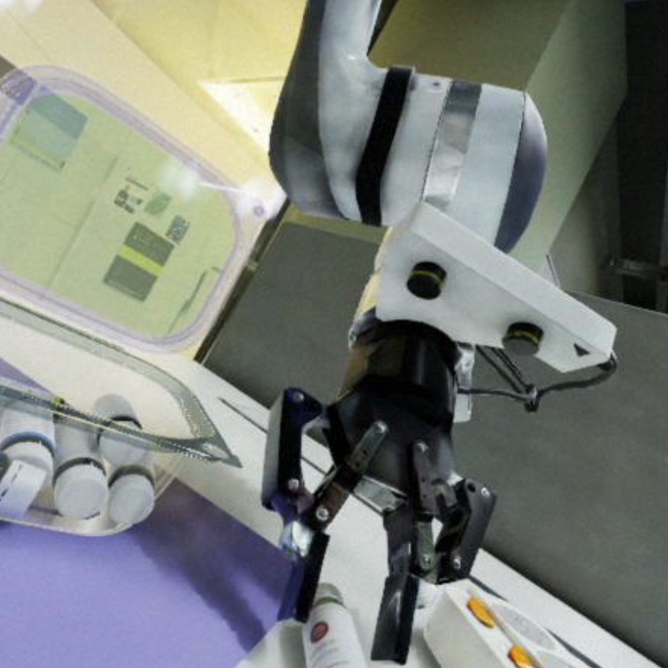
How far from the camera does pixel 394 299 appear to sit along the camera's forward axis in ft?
0.883

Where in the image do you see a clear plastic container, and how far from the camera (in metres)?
(43, 162), 0.306 metres

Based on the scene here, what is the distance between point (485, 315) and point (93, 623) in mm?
226

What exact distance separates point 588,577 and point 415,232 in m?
0.542

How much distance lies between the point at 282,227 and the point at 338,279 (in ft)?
0.794

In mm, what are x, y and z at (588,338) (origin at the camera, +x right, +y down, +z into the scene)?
(133, 3, 233)

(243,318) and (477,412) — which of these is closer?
(477,412)

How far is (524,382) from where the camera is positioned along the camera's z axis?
0.353 m

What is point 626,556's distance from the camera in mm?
518

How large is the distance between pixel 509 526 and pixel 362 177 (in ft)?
1.724

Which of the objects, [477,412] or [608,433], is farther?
[477,412]

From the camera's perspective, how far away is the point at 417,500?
0.729 feet

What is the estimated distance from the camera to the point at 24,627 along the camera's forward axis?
138 millimetres

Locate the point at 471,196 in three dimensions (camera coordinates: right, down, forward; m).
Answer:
(0.084, -0.083, 0.278)

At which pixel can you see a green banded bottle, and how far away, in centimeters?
(332,623), 18.7 centimeters

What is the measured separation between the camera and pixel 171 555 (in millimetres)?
218

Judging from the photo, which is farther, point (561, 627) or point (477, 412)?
point (477, 412)

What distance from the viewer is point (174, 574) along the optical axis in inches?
8.01

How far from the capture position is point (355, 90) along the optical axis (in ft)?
0.917
